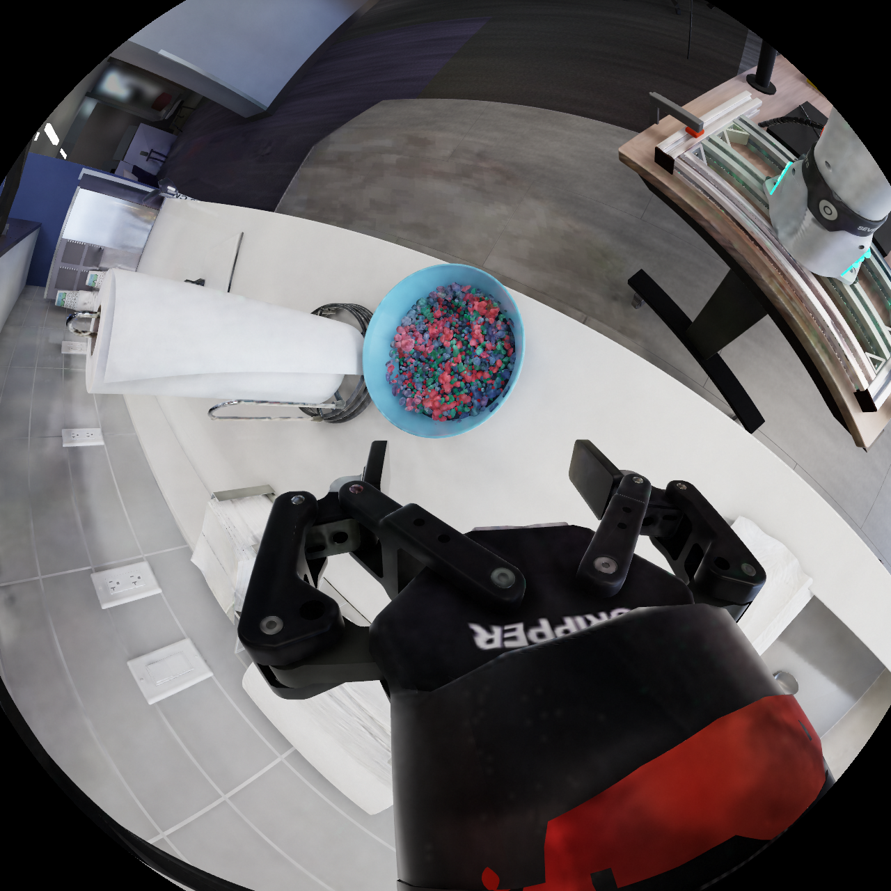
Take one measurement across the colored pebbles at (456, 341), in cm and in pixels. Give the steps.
Physical span ≈ 14.3 cm
Opposite edges: (431, 418), (474, 288)
Span in the image = √((474 − 431)² + (418 − 288)²) = 137 px
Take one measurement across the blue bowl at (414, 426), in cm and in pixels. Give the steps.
Physical span ≈ 17.8 cm
Opposite edges: (403, 430), (483, 270)
Span in the image = √((483 − 403)² + (430 − 270)²) = 179 px
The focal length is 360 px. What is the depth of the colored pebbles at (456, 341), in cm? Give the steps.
Depth = focal length × physical span ÷ span in the image = 360 × 14.3 ÷ 137 = 37.6 cm
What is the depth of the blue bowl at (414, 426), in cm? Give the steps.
Depth = focal length × physical span ÷ span in the image = 360 × 17.8 ÷ 179 = 35.8 cm
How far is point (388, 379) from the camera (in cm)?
38.5
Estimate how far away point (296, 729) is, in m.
0.293
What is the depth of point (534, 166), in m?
1.133
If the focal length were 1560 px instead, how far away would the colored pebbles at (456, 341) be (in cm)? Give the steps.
Depth = focal length × physical span ÷ span in the image = 1560 × 14.3 ÷ 137 = 162.8 cm
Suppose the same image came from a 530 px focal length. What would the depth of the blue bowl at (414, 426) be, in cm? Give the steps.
Depth = focal length × physical span ÷ span in the image = 530 × 17.8 ÷ 179 = 52.7 cm
